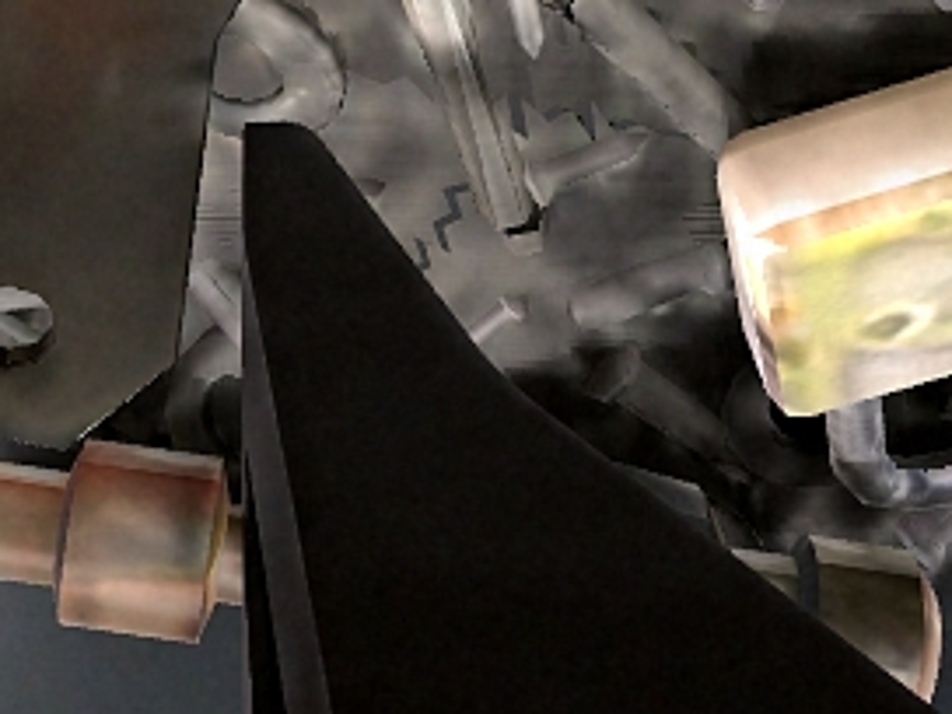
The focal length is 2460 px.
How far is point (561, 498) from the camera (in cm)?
6.9
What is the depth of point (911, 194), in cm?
16.1
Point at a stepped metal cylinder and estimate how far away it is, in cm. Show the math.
Pixel: (138, 540)
Endpoints: (93, 629), (118, 444)
Size in the image = sqrt((118 - 93)**2 + (629 - 444)**2) = 187 px
Real size ~ 1.4 cm
Distance from the camera = focal length * real size / size in the image = 2460 * 1.4 / 187 = 18.4 cm
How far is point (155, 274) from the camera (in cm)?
11.1
